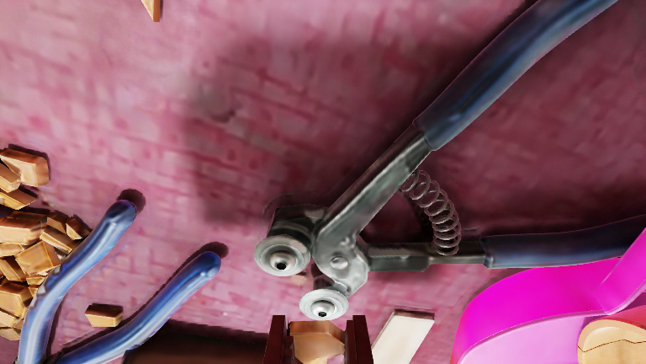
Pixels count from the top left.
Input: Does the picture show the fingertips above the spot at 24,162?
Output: no
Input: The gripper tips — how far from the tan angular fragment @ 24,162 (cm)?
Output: 12.0 cm
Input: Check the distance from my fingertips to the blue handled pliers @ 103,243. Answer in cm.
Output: 9.0 cm
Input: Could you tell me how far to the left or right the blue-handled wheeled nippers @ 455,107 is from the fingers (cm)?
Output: right 4.1 cm
